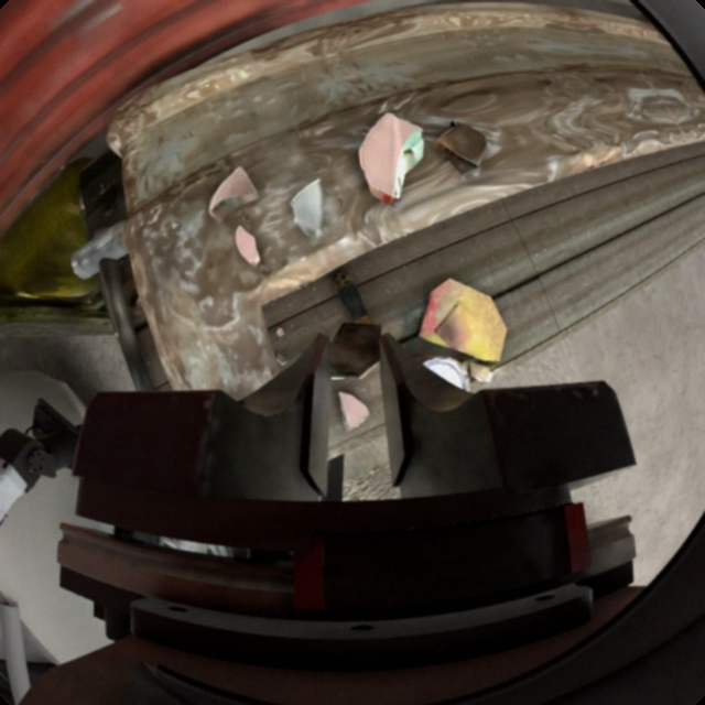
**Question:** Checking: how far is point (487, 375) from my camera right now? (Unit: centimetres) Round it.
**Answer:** About 44 centimetres

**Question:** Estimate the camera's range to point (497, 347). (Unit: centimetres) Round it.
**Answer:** About 45 centimetres

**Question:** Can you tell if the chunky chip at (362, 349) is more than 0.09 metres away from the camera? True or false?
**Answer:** True

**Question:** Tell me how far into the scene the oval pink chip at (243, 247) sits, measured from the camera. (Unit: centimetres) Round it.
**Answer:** About 22 centimetres

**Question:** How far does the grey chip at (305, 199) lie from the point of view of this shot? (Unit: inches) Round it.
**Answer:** About 8 inches

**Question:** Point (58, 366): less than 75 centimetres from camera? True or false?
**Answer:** False

